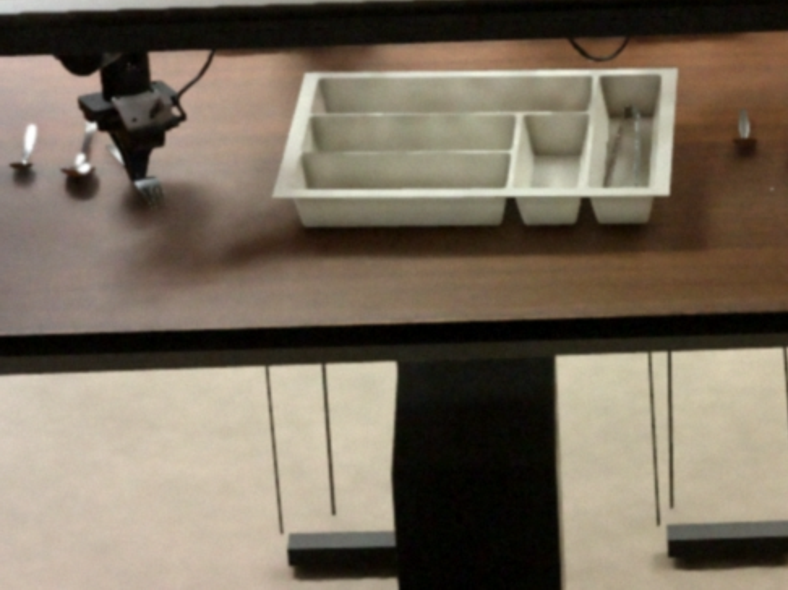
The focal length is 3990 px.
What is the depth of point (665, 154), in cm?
441.9
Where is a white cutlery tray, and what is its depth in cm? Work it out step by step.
Location: (419, 122)
Endpoints: (285, 150), (672, 145)
Size in pixels = √((672 − 285)² + (150 − 145)²) = 387 px
Physical size ≈ 43.3 cm
Distance from the camera = focal length × physical size / size in pixels = 3990 × 43.3 / 387 = 446.4 cm
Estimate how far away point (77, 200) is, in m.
4.490
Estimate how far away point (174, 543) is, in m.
5.256
